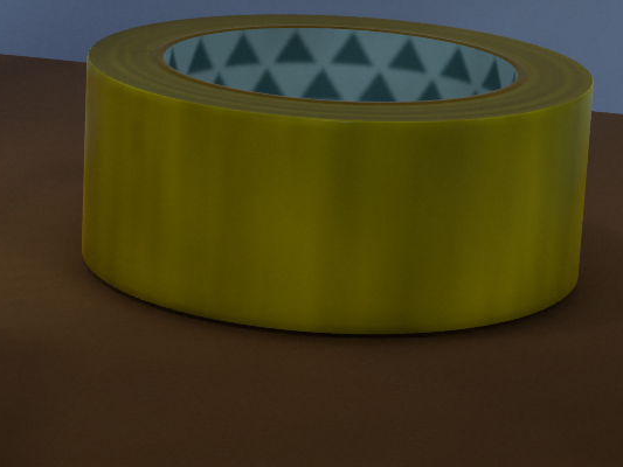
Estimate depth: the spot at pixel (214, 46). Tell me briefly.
About 58.1 centimetres.

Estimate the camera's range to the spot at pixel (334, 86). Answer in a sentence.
Its depth is about 59.6 centimetres.

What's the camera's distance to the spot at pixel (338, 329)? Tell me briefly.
51.5 centimetres from the camera.

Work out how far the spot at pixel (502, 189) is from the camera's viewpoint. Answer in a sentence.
It's about 51.9 centimetres away.

